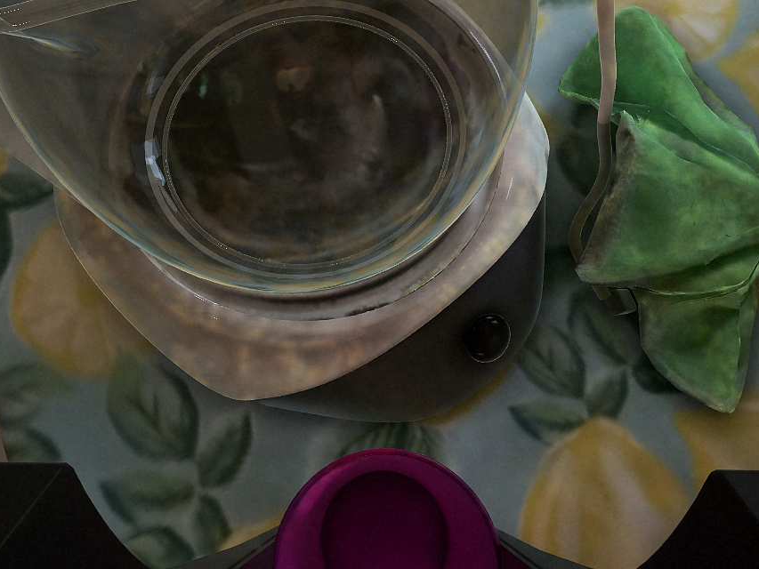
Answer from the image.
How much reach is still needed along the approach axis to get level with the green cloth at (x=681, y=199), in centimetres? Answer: 8.6
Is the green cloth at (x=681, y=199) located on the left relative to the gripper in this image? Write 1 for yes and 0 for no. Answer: 0
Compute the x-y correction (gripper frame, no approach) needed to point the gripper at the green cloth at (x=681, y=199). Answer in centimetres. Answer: 10.3 right, then 6.8 up
